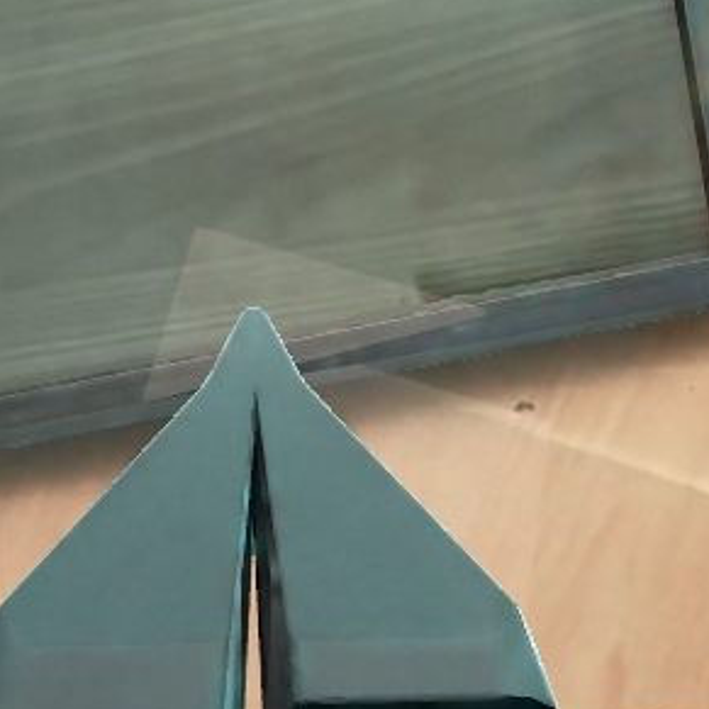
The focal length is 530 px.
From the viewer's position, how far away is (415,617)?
0.05 meters

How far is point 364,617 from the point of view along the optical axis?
49mm

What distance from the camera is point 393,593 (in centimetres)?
5.2

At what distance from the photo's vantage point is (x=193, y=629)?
4.6 cm

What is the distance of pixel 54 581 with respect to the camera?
47 mm

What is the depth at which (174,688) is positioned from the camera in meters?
0.04

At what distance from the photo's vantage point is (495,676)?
0.158 feet
